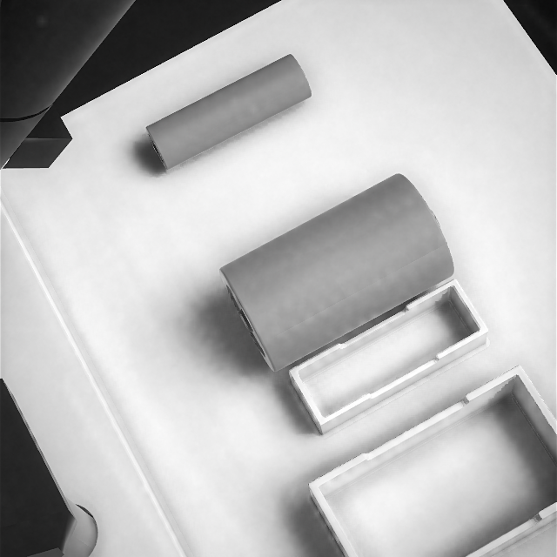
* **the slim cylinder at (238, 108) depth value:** 41.0 cm
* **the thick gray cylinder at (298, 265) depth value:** 37.1 cm
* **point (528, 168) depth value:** 41.0 cm
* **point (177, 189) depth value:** 41.7 cm
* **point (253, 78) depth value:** 41.2 cm
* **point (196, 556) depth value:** 38.1 cm
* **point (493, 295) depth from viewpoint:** 39.8 cm
